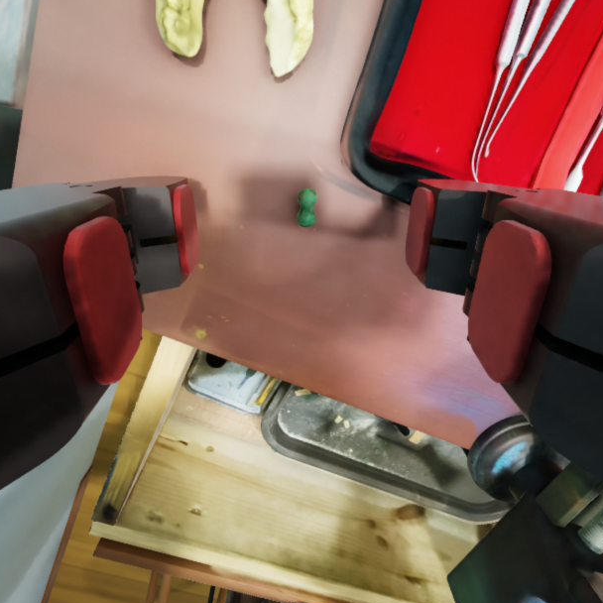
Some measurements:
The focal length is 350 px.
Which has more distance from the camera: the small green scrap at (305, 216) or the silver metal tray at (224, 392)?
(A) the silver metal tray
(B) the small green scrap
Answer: A
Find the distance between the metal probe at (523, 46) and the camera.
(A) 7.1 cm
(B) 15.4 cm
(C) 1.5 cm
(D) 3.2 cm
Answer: B
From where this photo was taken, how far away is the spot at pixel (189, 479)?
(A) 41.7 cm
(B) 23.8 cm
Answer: A
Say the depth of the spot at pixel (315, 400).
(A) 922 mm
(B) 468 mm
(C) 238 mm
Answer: B
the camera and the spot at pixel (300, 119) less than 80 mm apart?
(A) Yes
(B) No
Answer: B
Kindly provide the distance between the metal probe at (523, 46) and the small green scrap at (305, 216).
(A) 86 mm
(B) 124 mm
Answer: B
